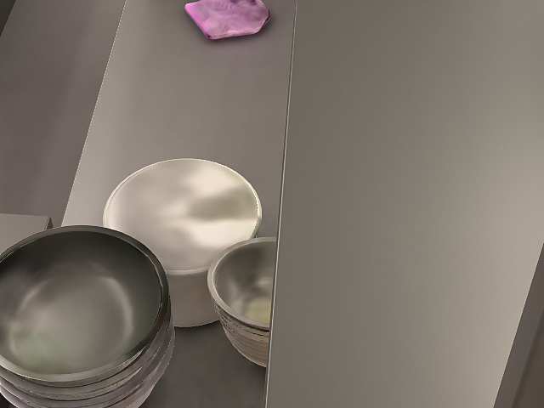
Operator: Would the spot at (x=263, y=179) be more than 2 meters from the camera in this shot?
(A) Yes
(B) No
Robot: B
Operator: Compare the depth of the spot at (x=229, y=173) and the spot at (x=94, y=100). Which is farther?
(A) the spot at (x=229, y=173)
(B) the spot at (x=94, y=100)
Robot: B
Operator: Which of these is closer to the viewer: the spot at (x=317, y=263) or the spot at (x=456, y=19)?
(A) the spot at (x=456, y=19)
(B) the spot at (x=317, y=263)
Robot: B
